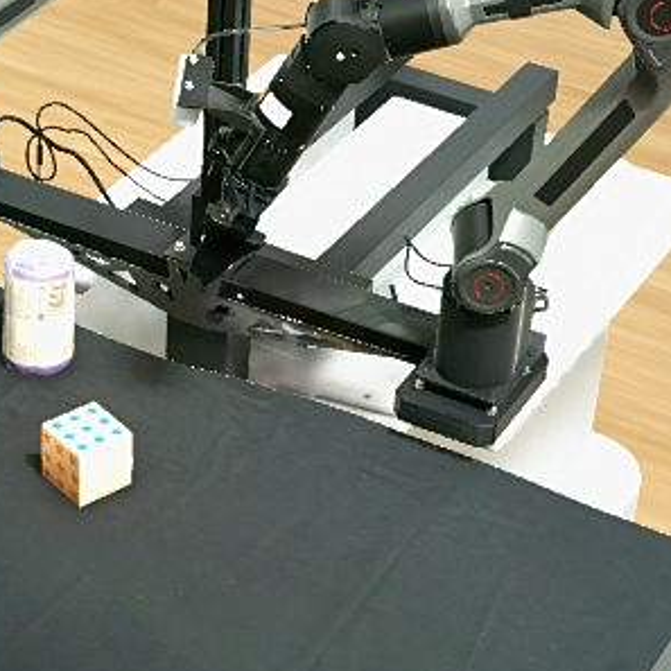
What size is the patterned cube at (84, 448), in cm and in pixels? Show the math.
True size: about 7.8 cm
Edges: (67, 413), (106, 494)
Size in pixels = sqrt((106 - 67)^2 + (494 - 413)^2) = 90 px
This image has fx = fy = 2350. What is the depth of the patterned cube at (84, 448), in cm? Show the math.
Depth = focal length * true size / size in pixels = 2350 * 7.8 / 90 = 203.7 cm
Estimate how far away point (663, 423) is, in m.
3.376
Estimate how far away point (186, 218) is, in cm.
237.4
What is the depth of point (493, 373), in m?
2.062
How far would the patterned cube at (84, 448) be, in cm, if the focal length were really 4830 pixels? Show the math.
Depth = focal length * true size / size in pixels = 4830 * 7.8 / 90 = 418.6 cm
